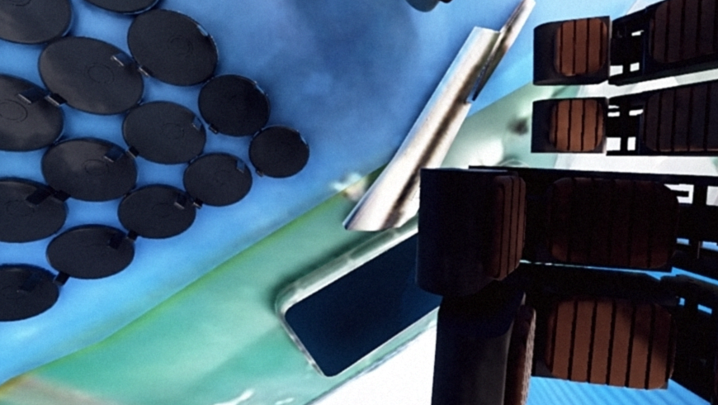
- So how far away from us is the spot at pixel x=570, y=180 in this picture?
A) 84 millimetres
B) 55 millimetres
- B) 55 millimetres
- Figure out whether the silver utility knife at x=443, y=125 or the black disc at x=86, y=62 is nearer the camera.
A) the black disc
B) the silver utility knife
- A) the black disc
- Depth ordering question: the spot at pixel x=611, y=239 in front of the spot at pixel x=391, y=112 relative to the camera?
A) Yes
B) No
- A) Yes
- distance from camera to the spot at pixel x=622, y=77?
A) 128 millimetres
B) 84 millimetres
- B) 84 millimetres
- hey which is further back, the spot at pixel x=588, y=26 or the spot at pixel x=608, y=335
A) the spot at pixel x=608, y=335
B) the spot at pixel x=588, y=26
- B) the spot at pixel x=588, y=26
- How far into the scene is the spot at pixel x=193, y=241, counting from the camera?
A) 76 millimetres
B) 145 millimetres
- B) 145 millimetres
